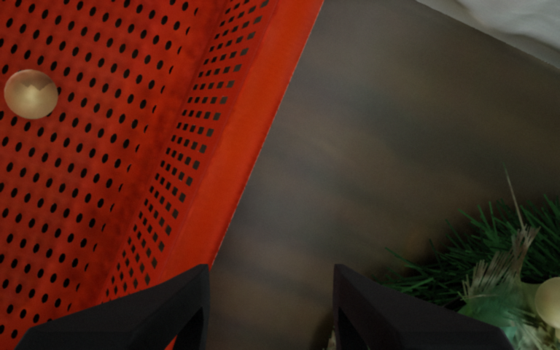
The distance from the camera to the gold ornament ball at (30,89) is 10.3 inches.
From the look of it, the green wreath at (518,306) is 10.4 inches from the camera.
Out of the red plastic basket at (216,189) and the spot at (94,168), the one further from the camera is the spot at (94,168).
Measured from the camera, the spot at (510,302) is 10.4 inches away.
The camera sees the spot at (378,133) at a depth of 12.8 inches.
